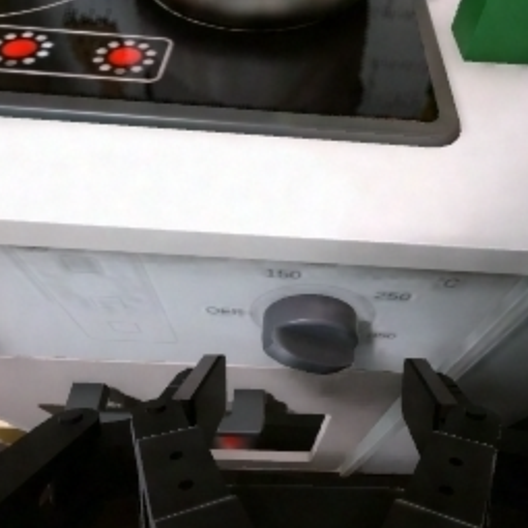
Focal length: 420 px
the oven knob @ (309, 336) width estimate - 4 centimeters.
